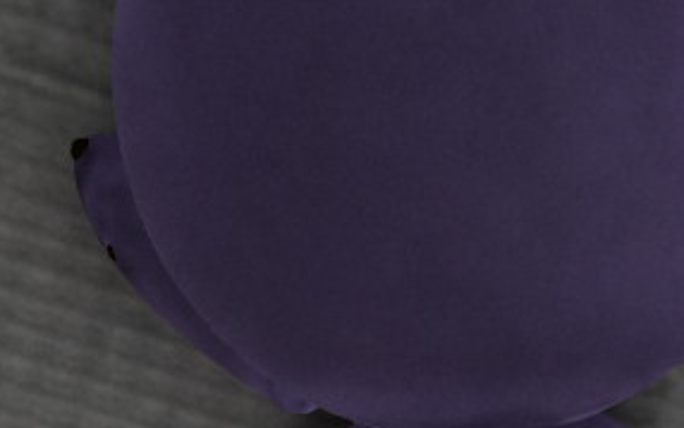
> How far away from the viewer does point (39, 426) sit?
Estimated at 222mm.
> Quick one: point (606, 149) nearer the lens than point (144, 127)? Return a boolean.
True
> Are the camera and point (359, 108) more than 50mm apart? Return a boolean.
True
